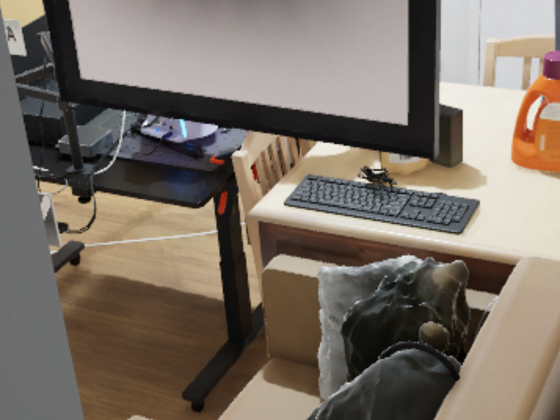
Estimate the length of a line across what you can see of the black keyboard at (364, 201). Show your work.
Real span: about 44.5 cm
Opposite edges: (293, 190), (471, 218)
Span in pixels = sqrt((471 - 293)^2 + (218 - 190)^2) = 180 px
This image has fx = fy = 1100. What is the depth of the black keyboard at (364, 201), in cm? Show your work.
Distance from the camera = focal length * real span / span in pixels = 1100 * 44.5 / 180 = 271.9 cm
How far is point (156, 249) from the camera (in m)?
4.154
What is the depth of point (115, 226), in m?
4.346
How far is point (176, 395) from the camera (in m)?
3.373
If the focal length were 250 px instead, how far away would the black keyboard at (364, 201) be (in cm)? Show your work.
Distance from the camera = focal length * real span / span in pixels = 250 * 44.5 / 180 = 61.8 cm
